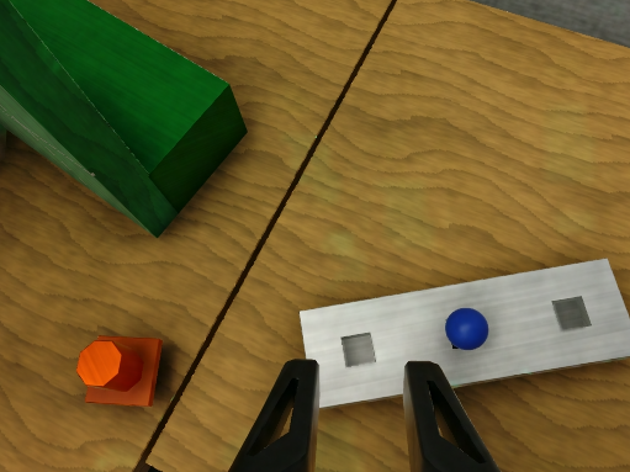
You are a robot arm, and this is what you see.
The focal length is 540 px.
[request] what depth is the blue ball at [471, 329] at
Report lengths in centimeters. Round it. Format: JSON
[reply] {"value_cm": 12}
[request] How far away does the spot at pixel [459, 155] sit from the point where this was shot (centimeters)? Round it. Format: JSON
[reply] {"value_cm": 16}
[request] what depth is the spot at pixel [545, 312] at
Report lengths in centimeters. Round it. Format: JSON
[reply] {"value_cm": 13}
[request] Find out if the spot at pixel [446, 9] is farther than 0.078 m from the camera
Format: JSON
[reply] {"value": true}
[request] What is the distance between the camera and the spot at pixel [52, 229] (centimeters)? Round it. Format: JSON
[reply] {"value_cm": 16}
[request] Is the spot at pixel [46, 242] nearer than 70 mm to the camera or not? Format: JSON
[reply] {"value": false}
